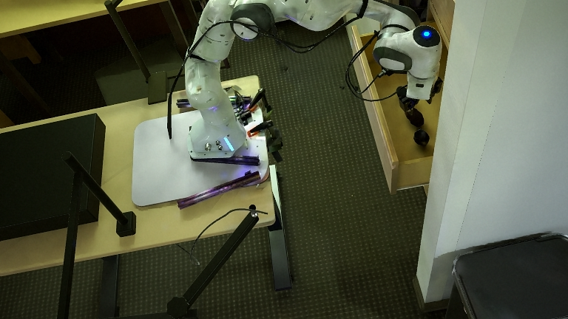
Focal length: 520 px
Which of the brown wooden furniture at 431,10 or the surface at 231,292 is the shorter distance from the camera? Tell me briefly.
Answer: The brown wooden furniture at 431,10 is nearer.
Work out how far the surface at 128,61 is from the camera's viewpoint. No need to be exact. Tell me briefly.
Answer: It's roughly 2.9m from the lens.
Can you tell how far the surface at 149,165 is from the camera? No need to be exact. Tell me briefly.
Answer: That's 2.0m.
Hey, which is nearer the camera, the surface at 379,294 or the surface at 140,191? Tell me briefly.
Answer: The surface at 140,191 is nearer the lens.
